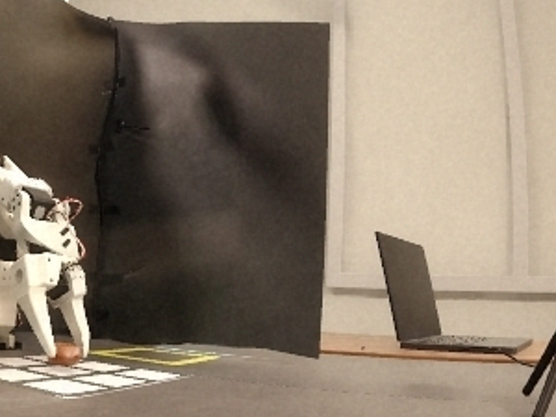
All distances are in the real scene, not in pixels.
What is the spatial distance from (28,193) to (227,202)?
1.047 feet

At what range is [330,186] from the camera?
80.38 inches

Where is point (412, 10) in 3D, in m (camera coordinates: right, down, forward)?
(0.504, -0.735, 2.077)

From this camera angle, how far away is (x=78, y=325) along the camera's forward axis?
559 millimetres

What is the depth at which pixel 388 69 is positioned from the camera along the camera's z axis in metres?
2.076

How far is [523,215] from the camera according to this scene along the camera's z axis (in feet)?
5.894

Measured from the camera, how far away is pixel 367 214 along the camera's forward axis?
6.631ft

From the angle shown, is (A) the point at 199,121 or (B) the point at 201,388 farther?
(A) the point at 199,121

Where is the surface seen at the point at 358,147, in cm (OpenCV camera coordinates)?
(28.5, -21.6, 207.0)

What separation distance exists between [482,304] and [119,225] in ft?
4.387

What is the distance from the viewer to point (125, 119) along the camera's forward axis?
0.940 metres

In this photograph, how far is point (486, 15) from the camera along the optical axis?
77.75 inches

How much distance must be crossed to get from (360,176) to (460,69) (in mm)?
526

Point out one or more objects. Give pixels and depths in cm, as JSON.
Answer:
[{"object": "laptop", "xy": [410, 328], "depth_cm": 113.5}]

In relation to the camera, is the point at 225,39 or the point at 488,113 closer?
the point at 225,39

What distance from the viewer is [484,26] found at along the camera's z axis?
77.63 inches

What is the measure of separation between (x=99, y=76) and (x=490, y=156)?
1.401 metres

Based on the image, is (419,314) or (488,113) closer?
(419,314)
